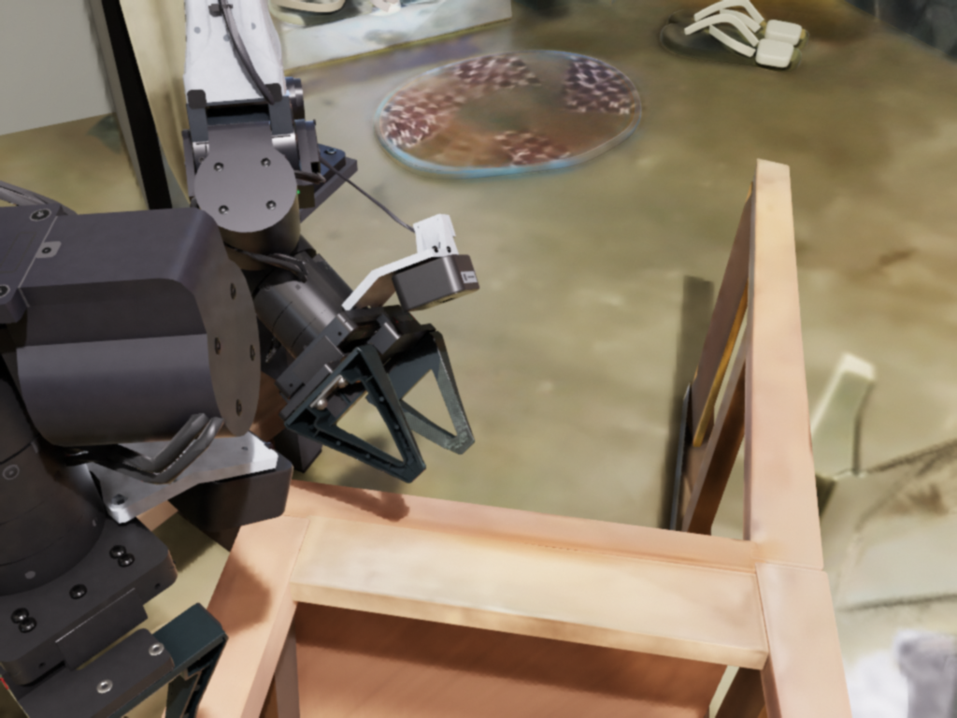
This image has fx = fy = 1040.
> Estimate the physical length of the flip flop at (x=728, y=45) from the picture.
0.8 feet
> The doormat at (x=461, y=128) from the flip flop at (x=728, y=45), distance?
1.8 feet
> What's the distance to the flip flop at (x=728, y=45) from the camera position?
6.3 feet
